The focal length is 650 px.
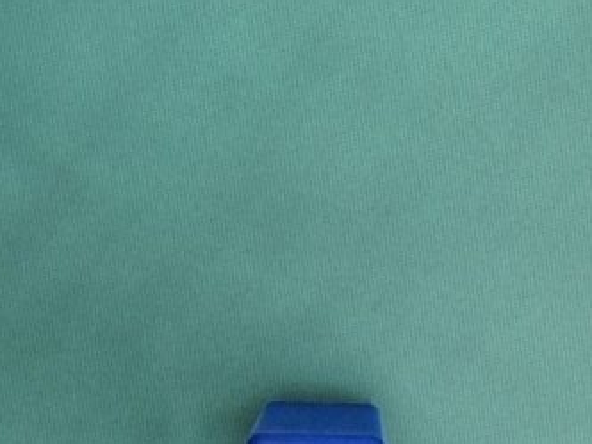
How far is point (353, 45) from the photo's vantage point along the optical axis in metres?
0.22

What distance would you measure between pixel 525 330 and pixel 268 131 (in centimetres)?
11.1

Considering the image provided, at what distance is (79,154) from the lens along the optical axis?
0.747 feet

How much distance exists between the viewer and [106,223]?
0.23 metres

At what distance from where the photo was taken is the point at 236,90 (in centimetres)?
22.3

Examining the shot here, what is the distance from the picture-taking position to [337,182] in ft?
0.72

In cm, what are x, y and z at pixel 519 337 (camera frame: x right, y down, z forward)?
(7.7, 4.0, 21.5)

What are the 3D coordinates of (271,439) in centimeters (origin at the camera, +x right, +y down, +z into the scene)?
(-0.7, 6.2, 18.3)

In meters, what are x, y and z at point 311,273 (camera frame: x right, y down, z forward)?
(0.006, 0.018, 0.221)

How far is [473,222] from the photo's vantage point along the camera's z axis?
217 mm

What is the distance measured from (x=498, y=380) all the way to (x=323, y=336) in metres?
0.06

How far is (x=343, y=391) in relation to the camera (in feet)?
0.72

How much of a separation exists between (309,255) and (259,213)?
2.2 centimetres

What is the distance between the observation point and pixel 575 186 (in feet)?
0.70

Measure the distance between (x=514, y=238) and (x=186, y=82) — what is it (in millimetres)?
123

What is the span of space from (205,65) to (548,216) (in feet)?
0.42

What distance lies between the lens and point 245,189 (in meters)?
0.22

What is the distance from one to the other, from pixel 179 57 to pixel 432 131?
0.09 meters
